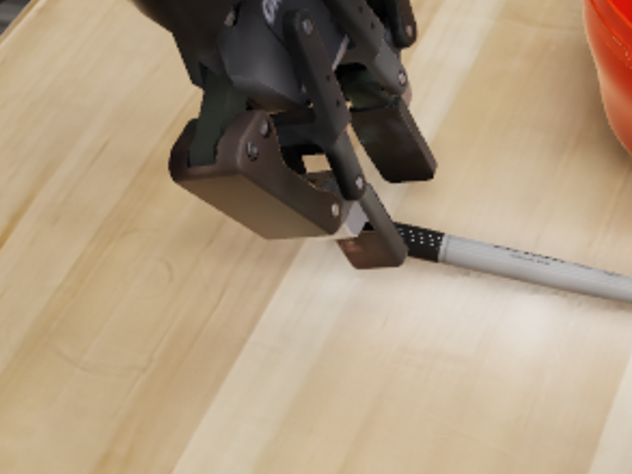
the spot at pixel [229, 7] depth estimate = 37 cm.
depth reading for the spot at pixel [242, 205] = 40 cm.
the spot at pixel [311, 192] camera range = 40 cm.
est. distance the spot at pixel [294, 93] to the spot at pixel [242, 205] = 4 cm.
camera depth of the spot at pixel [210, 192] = 39 cm.
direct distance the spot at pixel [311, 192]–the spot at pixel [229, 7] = 6 cm.
